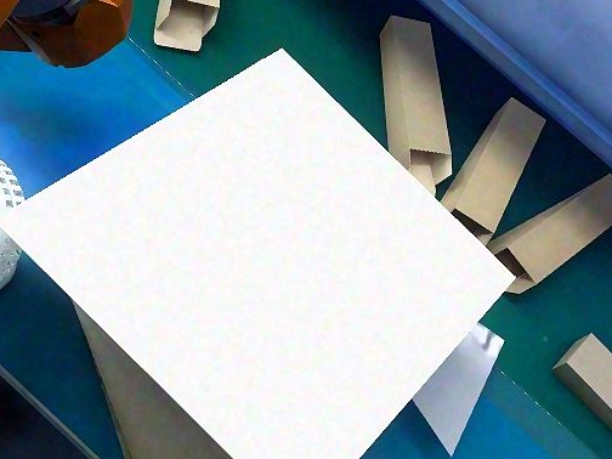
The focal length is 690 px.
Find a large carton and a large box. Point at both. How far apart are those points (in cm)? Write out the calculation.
Large carton: at (154, 428), depth ≈ 66.6 cm
Large box: at (285, 209), depth ≈ 66.5 cm
Difference in the image plane ≈ 24.5 cm
Depth difference = 66.6 - 66.5 = 0.1 cm
Straight-line distance = √(difference in the image plane² + depth difference²) = √(24.5² + 0.1²) = 24.5 cm
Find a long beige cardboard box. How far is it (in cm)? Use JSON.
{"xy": [590, 378], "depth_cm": 93.0}
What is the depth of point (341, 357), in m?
0.617
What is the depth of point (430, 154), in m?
1.064
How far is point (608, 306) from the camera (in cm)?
105.3
